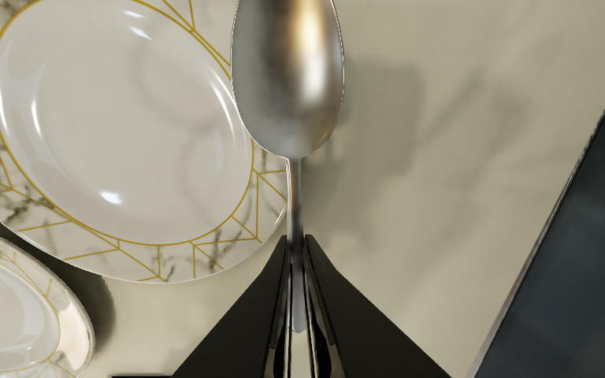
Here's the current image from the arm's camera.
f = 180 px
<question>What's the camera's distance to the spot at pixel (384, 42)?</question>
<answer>5.3 inches, roughly.</answer>
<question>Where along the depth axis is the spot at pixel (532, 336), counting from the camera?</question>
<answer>Roughly 10.4 inches.</answer>
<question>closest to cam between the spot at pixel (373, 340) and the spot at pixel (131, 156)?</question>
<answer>It looks like the spot at pixel (373, 340) is nearer.</answer>
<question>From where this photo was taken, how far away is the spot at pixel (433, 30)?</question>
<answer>5.2 inches or so.</answer>
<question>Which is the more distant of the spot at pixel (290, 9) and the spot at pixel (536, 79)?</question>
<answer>Looks like the spot at pixel (536, 79).</answer>
